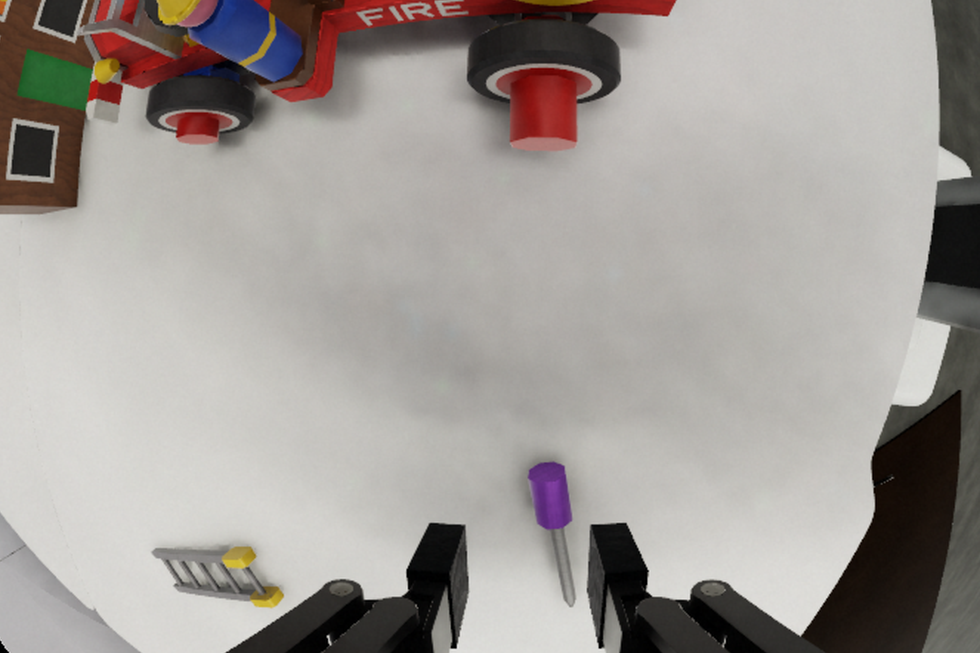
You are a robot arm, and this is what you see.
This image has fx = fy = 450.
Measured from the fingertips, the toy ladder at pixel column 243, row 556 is 19.7 centimeters away.
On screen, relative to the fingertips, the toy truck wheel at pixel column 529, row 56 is higher.
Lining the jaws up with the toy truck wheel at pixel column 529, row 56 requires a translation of 0.0 centimeters to the right and 11.9 centimeters up.
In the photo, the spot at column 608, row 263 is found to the right of the gripper.
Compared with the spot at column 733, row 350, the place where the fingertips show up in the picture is lower.
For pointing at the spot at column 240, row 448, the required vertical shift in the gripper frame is down.
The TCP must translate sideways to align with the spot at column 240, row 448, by 14.1 centimeters to the left.
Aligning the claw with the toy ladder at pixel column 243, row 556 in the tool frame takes 15.1 centimeters to the left and 8.2 centimeters down.
